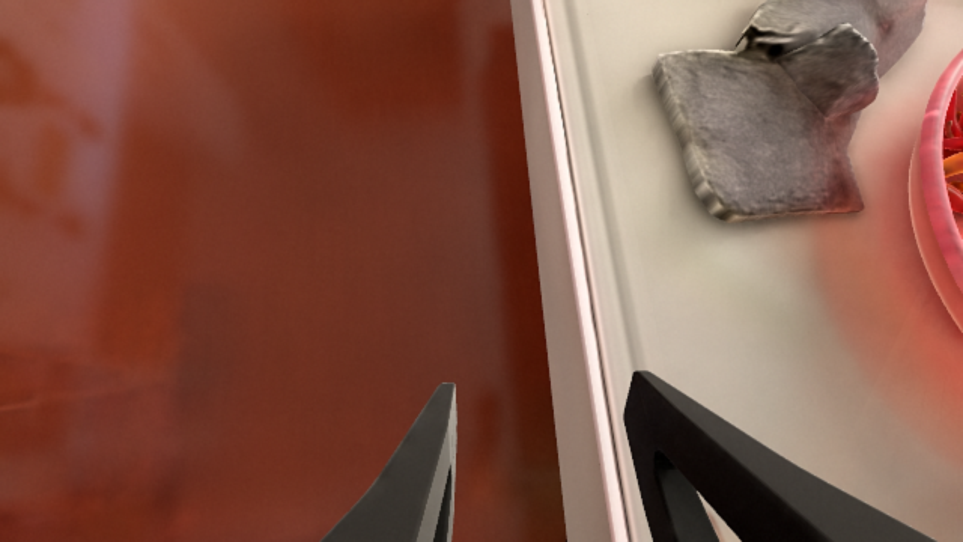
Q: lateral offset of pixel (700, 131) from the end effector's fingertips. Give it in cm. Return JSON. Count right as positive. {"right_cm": 14.9}
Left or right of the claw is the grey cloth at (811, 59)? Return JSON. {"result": "right"}
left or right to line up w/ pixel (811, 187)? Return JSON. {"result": "right"}
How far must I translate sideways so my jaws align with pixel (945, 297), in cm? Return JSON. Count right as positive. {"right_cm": 27.8}
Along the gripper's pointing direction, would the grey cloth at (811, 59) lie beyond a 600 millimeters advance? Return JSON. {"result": false}
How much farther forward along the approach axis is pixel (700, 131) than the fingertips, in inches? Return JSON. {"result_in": 9.7}
